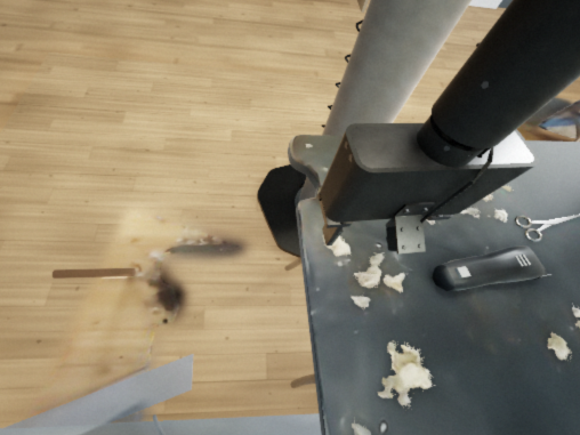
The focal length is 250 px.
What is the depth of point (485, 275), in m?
0.346
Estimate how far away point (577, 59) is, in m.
0.111
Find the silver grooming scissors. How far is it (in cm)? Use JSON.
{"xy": [546, 223], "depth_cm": 43.6}
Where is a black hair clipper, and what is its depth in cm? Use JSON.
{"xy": [498, 260], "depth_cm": 35.6}
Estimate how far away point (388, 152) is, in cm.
17.7
